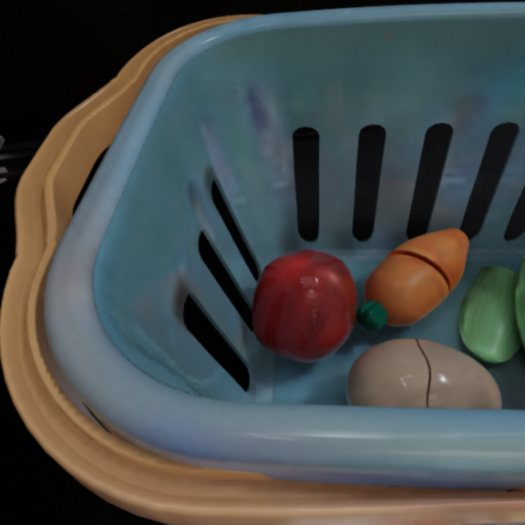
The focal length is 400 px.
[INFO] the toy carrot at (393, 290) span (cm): 5
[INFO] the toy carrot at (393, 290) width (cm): 3
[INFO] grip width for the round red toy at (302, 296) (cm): 5
